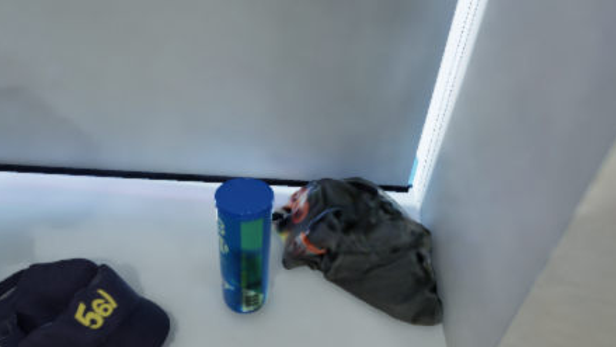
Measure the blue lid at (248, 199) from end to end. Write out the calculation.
True size ~ 7.8 cm
Endpoints: (214, 199), (275, 199)
Apparent size = 275 - 214 = 61 px
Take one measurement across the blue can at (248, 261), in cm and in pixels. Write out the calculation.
True size ~ 7.3 cm
Endpoints: (219, 261), (270, 261)
Apparent size = 270 - 219 = 51 px
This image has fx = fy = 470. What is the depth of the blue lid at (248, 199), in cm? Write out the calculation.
Distance = focal length * true size / apparent size = 470 * 7.8 / 61 = 60.1 cm
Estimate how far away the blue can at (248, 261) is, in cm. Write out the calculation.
Distance = focal length * true size / apparent size = 470 * 7.3 / 51 = 67.3 cm
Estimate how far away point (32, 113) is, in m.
0.821
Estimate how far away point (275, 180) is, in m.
0.911
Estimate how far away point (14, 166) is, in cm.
89.3
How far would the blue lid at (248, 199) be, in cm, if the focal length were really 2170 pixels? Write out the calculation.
Distance = focal length * true size / apparent size = 2170 * 7.8 / 61 = 277.5 cm
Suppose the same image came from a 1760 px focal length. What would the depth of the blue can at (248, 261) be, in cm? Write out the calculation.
Distance = focal length * true size / apparent size = 1760 * 7.3 / 51 = 251.9 cm
